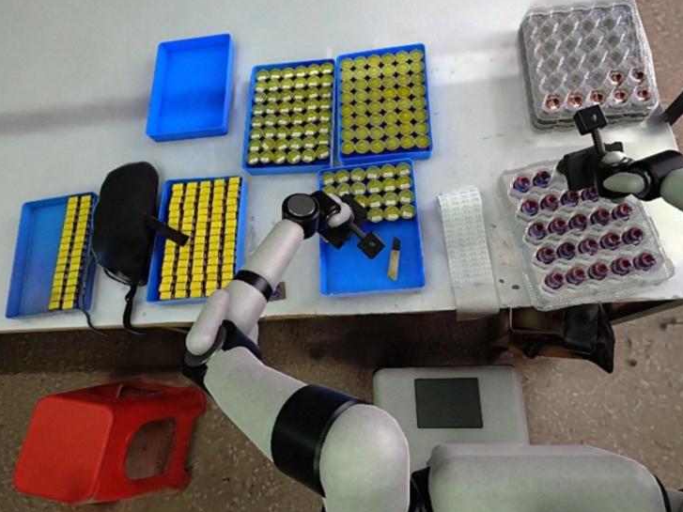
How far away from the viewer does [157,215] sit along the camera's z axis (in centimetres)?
110.6

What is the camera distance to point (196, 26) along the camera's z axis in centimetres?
128.4

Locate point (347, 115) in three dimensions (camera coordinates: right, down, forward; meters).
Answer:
(0.015, -0.353, 1.072)

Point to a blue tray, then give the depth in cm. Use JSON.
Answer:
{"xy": [162, 214], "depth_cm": 105.8}

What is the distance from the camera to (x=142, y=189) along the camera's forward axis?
3.430 ft

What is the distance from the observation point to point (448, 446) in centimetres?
47.2

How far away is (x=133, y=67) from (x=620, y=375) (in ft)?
6.14

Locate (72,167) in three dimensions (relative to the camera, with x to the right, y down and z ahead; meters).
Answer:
(-0.751, -0.246, 1.197)

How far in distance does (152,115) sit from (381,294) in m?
0.80

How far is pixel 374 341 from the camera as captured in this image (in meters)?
1.64

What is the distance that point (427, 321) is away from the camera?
163.0 centimetres

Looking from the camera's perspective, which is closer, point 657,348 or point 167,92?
point 167,92

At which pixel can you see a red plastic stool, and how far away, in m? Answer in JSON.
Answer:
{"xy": [66, 431], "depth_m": 1.243}

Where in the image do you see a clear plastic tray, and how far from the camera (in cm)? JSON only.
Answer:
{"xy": [552, 296], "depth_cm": 83.6}

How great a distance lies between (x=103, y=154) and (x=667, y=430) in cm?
195.3

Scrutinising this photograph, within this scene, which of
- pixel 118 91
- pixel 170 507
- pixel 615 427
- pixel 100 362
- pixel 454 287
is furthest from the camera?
pixel 100 362

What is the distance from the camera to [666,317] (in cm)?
150.6

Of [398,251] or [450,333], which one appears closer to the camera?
[398,251]

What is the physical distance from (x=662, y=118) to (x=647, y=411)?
3.270ft

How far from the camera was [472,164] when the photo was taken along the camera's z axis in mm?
1011
